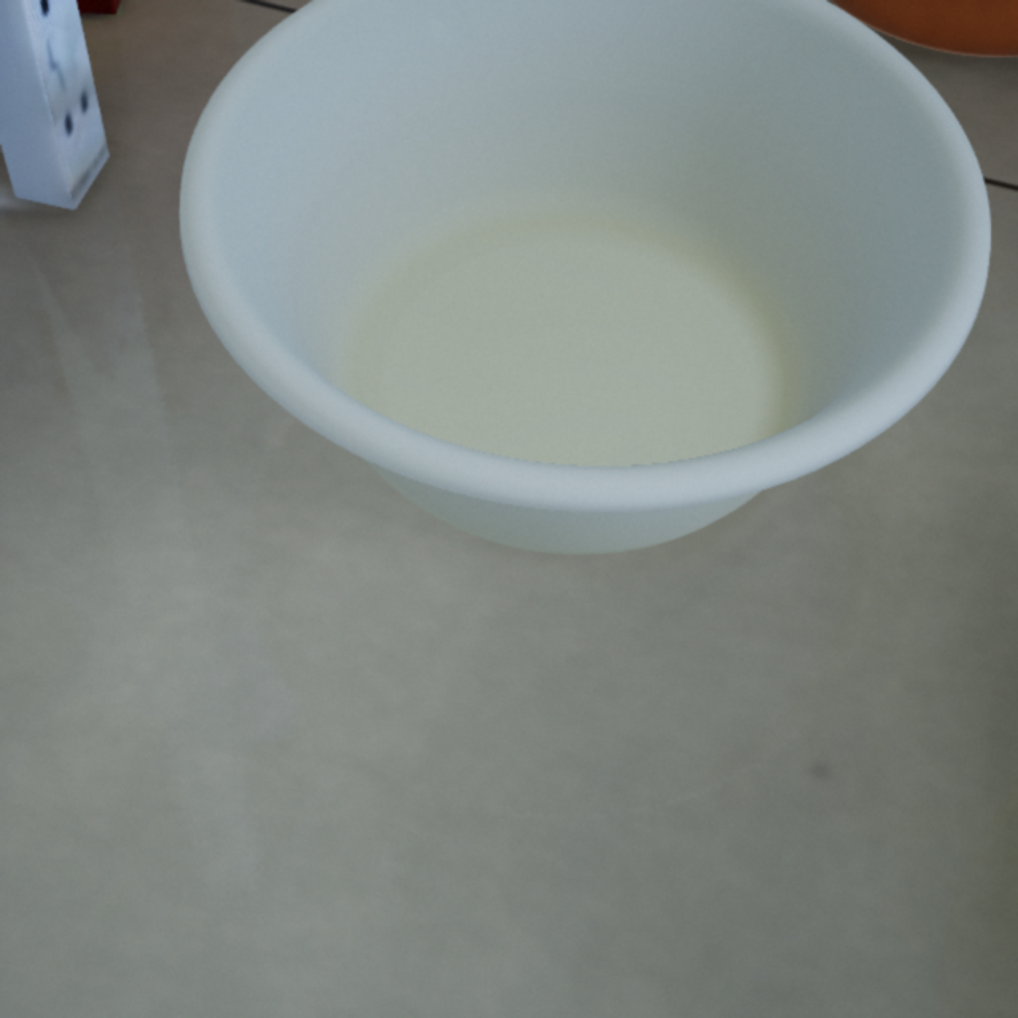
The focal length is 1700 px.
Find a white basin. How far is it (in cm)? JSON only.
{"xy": [656, 250], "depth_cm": 75.0}
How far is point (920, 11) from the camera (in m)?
0.809
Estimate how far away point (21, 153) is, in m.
0.739
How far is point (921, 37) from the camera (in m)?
0.826
